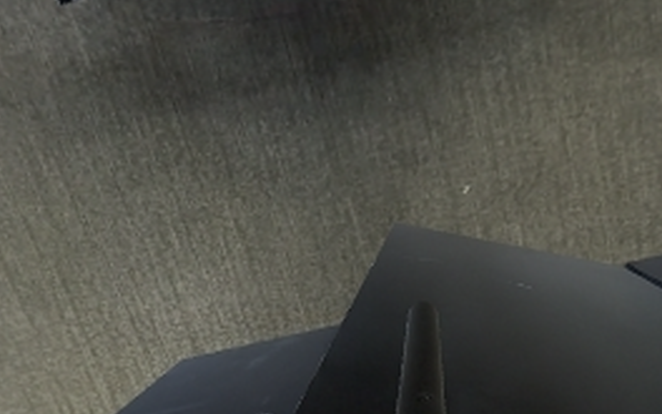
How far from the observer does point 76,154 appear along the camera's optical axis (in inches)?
33.48

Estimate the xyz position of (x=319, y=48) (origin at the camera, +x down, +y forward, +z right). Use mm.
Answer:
(-201, 767, 3)

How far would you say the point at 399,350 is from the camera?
0.225 meters

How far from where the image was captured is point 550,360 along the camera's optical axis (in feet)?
0.768

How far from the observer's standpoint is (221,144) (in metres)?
0.806

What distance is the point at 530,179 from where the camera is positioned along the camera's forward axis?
719mm

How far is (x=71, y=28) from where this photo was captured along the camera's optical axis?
2.734 ft

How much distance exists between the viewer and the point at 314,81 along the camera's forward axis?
0.771m

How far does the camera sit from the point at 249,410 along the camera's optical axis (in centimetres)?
47.9

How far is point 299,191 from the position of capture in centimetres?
78.9

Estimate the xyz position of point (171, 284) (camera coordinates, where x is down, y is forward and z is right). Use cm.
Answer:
(13.6, 84.2, -23.0)
